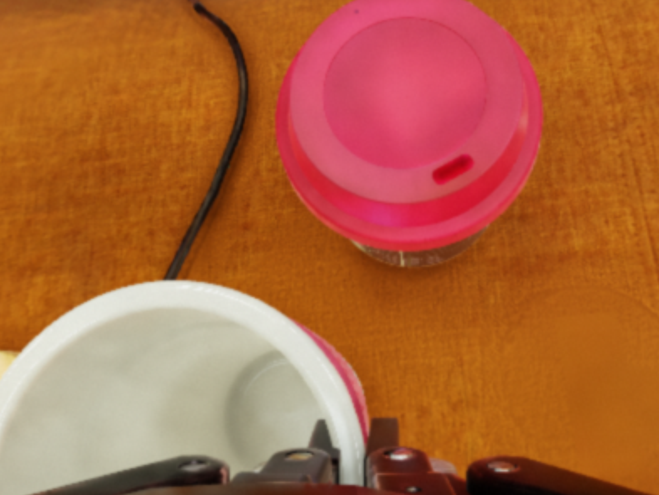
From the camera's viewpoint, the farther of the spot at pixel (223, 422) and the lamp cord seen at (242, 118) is the lamp cord seen at (242, 118).
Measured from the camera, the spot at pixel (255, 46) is 364mm away.
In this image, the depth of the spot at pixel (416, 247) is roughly 208mm.
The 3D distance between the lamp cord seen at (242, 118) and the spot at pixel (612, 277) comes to 211mm.
